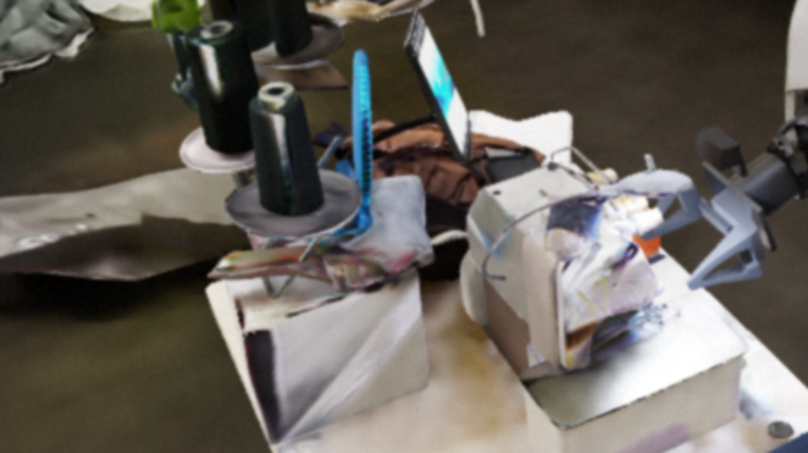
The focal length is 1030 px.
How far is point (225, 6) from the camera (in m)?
0.97
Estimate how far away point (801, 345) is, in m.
2.15
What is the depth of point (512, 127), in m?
1.42
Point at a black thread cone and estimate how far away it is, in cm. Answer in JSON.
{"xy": [225, 67], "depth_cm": 88.3}
